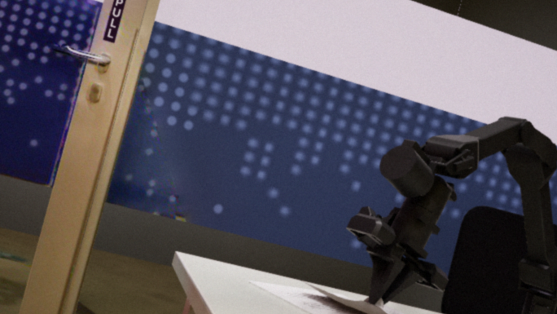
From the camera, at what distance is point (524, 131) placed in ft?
4.046

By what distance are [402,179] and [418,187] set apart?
0.114 feet

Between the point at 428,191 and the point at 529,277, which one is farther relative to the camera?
the point at 529,277

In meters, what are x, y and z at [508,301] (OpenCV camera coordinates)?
(0.744, 0.466, 2.415)

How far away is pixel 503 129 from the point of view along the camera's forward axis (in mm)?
1200

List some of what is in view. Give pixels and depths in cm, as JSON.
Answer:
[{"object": "white sheet", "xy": [376, 311], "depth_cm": 108.9}]

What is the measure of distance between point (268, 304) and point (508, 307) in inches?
62.53

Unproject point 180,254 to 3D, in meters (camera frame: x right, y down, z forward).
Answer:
(-0.169, 0.167, 1.280)

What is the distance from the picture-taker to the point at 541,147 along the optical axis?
125.4cm

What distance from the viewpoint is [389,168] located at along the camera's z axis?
3.470 ft

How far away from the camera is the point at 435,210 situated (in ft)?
3.584

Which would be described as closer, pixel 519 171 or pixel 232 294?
pixel 232 294

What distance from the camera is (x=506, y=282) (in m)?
2.425

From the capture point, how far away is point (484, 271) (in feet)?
7.967

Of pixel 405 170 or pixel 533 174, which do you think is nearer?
pixel 405 170

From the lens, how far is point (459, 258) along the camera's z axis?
243.2cm

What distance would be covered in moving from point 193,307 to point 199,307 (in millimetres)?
46

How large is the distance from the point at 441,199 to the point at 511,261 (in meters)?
1.464
